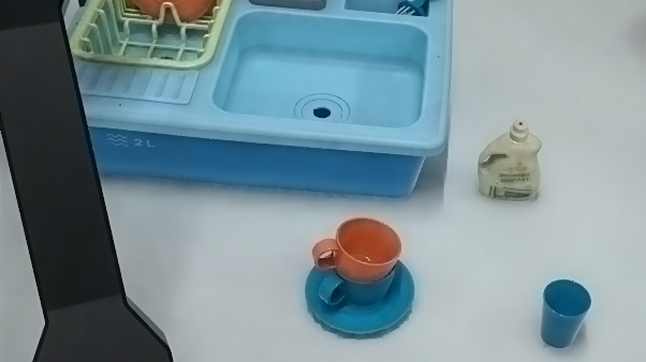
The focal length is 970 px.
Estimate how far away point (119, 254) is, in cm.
90.1
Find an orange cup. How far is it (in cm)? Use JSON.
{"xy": [379, 244], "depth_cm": 87.3}
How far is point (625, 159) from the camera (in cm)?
103.9
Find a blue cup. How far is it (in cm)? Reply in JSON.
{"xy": [558, 323], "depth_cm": 82.6}
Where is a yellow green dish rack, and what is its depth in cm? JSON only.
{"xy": [217, 15], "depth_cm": 99.9}
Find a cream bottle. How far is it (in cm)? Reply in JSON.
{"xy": [500, 181], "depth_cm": 96.2}
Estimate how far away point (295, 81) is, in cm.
103.5
